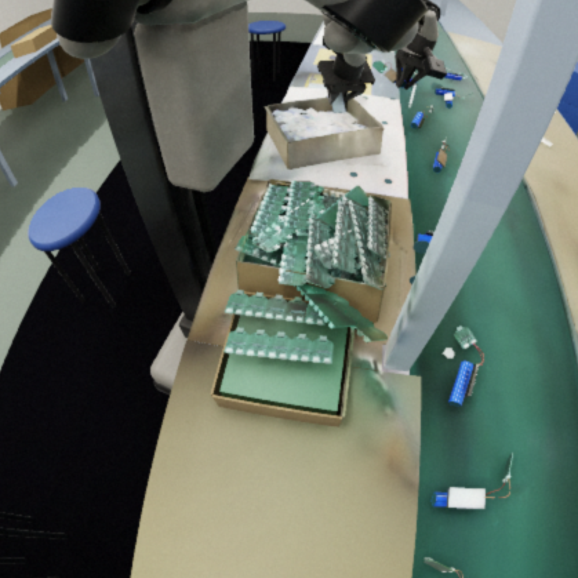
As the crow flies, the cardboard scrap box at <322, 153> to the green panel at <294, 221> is 0.277m.
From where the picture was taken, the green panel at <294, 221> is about 0.571m away.
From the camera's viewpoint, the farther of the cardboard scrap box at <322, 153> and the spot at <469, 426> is the cardboard scrap box at <322, 153>.
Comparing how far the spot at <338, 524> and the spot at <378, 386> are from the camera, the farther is the spot at <378, 386>.
